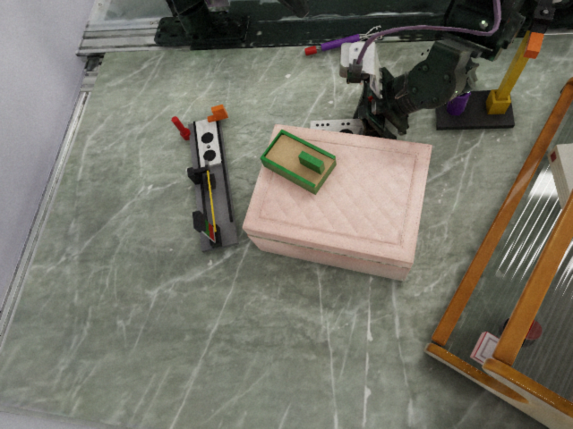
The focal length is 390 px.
Taking the pink jewelry box located at (338, 229) as the closer one, how much farther is the point at (110, 1)?
It's 40 cm farther away.
Is it more than 30 cm from the camera to the case located at (276, 167)? Yes or no?
Yes.
At what distance from the camera does the cover located at (302, 156) appear?
Estimated at 51 cm.
I'd like to know which is nearer the camera: the point at (561, 424) or the point at (381, 368).
Should be the point at (561, 424).
Estimate the camera's range to the point at (354, 204).
Somewhere near 52 cm.
